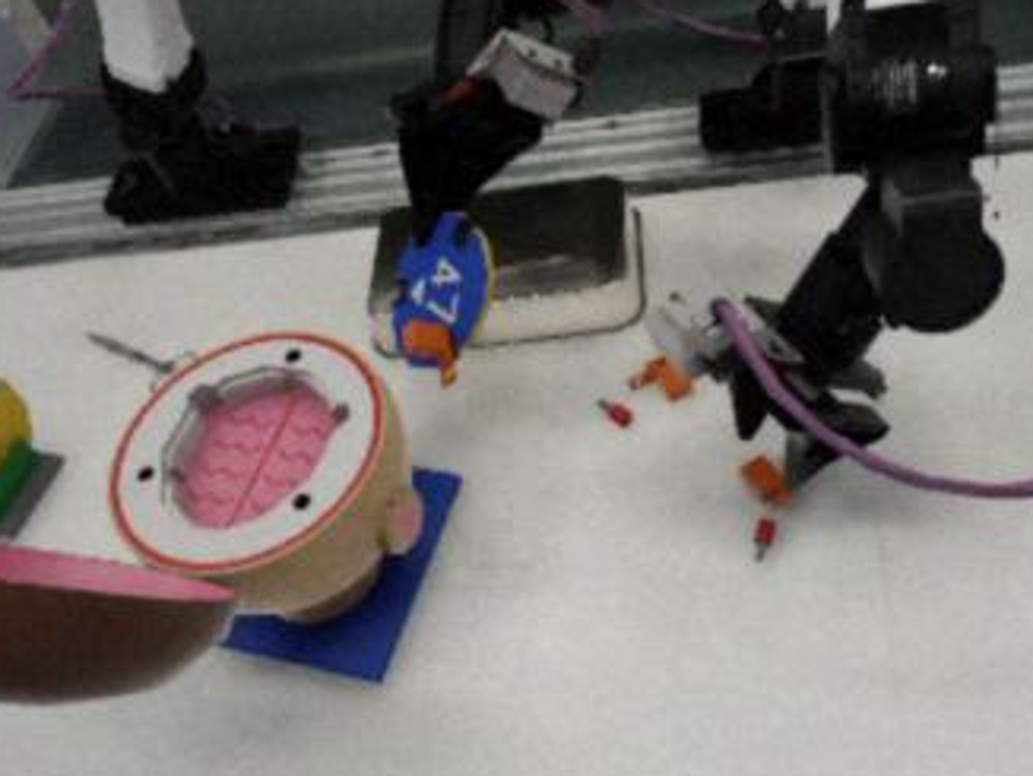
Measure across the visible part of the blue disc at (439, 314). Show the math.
Physical span ≈ 11.3 cm
Opposite edges: (431, 370), (455, 212)
Span in pixels = √((455 - 431)² + (370 - 212)²) = 160 px
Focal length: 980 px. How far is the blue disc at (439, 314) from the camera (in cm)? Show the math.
Depth = focal length × physical span / span in pixels = 980 × 11.3 / 160 = 69.2 cm
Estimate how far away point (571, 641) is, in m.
0.666
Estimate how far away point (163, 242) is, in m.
1.027
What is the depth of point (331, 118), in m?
1.047
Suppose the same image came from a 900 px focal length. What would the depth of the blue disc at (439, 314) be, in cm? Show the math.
Depth = focal length × physical span / span in pixels = 900 × 11.3 / 160 = 63.6 cm
